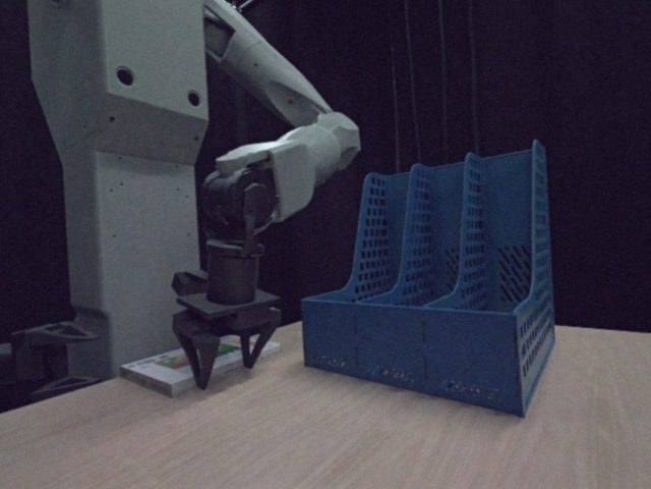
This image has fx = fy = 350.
**Question:** Is the spot at pixel x=115, y=255 out past 100 centimeters from the camera? Yes or no?
**Answer:** No

**Question:** Relative to the camera, is the spot at pixel x=140, y=159 nearer than the spot at pixel x=181, y=355? Yes or no?
**Answer:** No

**Question:** At what distance from the camera does the white book at pixel x=171, y=370 appear? No need to be exact.
**Answer:** Around 43 centimeters

**Question:** Is it more than 60 centimeters from the camera to the spot at pixel x=348, y=361? Yes or no?
**Answer:** No

**Question:** Please verify whether the lens is less than 70 centimeters from the spot at pixel x=466, y=418. Yes or no?
**Answer:** Yes

**Question:** Length of the straight line joining the white book at pixel x=171, y=370 and the spot at pixel x=466, y=418? No need to be exact.
**Answer:** Around 34 centimeters

**Question:** Depth of the spot at pixel x=16, y=187 from the viewer? No need to be exact.
**Answer:** Around 159 centimeters

**Question:** Along the viewing direction, how far away is the spot at pixel x=275, y=61? No need to be exact.
**Answer:** Around 78 centimeters

